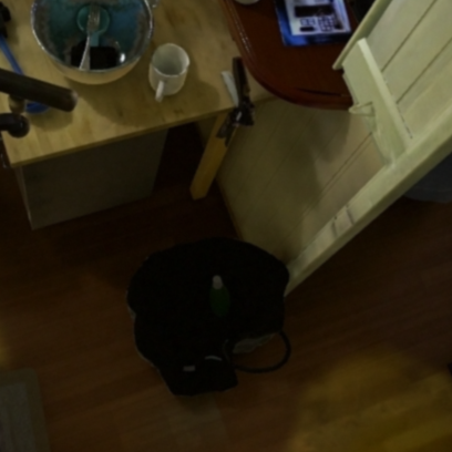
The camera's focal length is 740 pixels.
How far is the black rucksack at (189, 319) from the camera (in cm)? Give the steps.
Physical span ≈ 45.2 cm
Endpoints: (133, 331), (284, 301)
Span in the image = √((284 - 133)² + (331 - 301)²) = 154 px
Distance from the camera = focal length × physical span / span in the image = 740 × 45.2 / 154 = 217.2 cm
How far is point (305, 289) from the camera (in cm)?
255.5
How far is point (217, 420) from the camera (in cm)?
235.5
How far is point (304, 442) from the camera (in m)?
2.38
